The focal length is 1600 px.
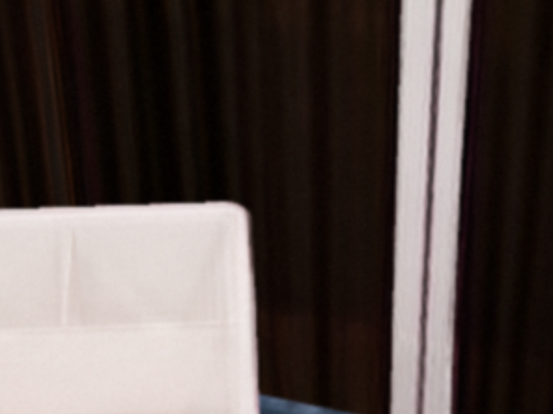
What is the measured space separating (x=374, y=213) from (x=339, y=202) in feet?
0.075

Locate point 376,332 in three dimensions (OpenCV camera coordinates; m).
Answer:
(0.065, 0.082, 1.033)

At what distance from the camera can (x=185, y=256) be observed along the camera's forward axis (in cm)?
60.0

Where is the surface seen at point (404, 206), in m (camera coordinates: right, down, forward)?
(0.077, -0.001, 0.963)

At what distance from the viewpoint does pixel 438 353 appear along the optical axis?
1.010 meters

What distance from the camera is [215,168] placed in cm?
98.2

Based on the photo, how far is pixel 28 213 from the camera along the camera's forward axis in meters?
0.588

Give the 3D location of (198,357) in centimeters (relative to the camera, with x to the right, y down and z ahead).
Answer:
(-2.7, 5.3, 56.5)

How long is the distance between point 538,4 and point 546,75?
0.041 metres

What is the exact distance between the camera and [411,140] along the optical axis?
3.064ft

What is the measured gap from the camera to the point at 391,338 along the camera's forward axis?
40.71 inches

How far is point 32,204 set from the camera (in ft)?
3.361

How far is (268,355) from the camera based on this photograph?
1.063 m

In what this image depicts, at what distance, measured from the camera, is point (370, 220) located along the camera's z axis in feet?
3.227
